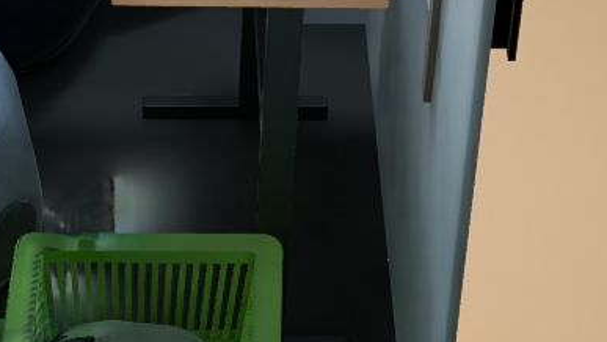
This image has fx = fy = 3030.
The distance between the lens and the green plastic basket at (25, 323) is 4.2 metres.
The distance from the camera to pixel (68, 14) comes out to 5.1 metres.
From the look of it, pixel (295, 215) is 4.9 metres from the camera.
Looking through the camera, pixel (378, 58) is about 5.0 metres away.
Pixel (88, 68) is at a depth of 5.2 metres.
From the look of it, pixel (270, 182) is 4.4 metres from the camera.
